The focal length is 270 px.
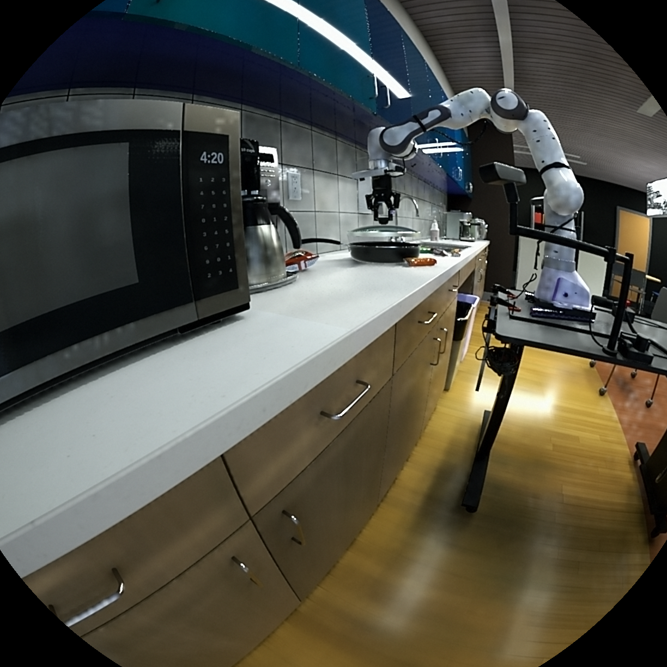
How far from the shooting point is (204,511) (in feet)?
0.739

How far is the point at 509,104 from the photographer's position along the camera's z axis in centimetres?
46.8

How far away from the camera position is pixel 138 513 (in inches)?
6.34

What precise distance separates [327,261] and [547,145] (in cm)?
87.2

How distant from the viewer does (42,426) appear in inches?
5.72

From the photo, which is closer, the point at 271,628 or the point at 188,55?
the point at 188,55

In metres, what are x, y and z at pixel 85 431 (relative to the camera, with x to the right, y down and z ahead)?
(-0.213, 0.086, 0.157)

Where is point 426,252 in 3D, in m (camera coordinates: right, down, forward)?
(0.440, -0.383, 1.205)

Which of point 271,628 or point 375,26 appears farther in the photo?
point 375,26

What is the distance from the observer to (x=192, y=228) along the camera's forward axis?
0.299 metres

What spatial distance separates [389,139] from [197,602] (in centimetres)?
113.6

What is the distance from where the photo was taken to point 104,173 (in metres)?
0.185

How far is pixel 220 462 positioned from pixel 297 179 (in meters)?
1.102

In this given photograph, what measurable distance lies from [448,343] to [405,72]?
4.700 feet

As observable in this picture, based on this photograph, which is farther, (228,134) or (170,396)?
(228,134)

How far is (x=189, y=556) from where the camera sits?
0.208 meters

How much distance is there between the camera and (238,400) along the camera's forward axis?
21.6 cm
